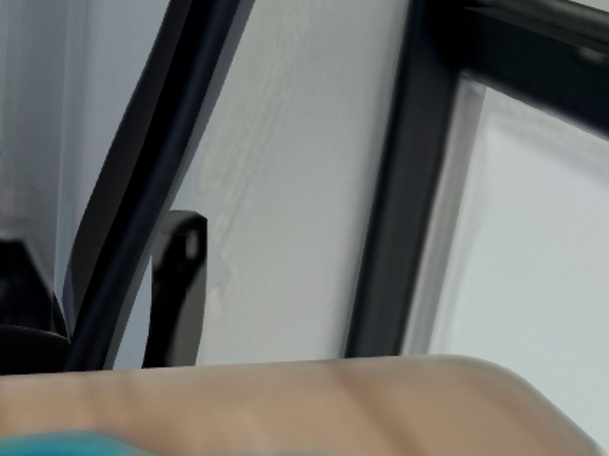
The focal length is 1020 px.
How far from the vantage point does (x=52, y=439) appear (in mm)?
519

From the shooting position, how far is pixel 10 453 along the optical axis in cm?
50.2

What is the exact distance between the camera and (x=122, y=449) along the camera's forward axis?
52.0cm

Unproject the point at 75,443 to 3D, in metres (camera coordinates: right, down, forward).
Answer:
(-0.118, 0.111, 0.518)

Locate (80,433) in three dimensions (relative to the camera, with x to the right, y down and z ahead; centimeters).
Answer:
(-11.7, 10.7, 52.8)

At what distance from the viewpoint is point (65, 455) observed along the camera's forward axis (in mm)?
507

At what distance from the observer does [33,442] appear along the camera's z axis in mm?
514

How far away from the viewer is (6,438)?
51.4 centimetres

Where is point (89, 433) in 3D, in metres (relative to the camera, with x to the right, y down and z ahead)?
(-0.113, 0.108, 0.529)

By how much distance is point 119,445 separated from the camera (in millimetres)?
523

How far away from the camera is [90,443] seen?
52.0cm

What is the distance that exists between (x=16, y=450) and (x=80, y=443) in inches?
1.27

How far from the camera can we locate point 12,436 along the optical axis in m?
0.52
